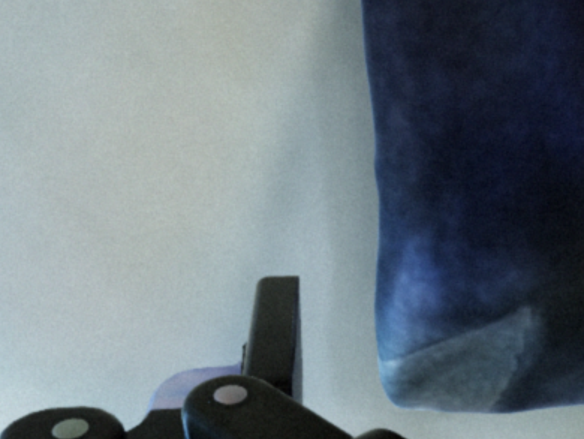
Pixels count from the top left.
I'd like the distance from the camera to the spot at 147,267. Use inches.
11.8 inches
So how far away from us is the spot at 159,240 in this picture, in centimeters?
29.4 centimeters
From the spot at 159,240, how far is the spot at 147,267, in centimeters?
1.1 centimeters
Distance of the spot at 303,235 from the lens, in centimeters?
28.8 centimeters
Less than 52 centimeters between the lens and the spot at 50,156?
Yep
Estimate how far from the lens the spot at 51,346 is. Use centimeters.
31.6 centimeters
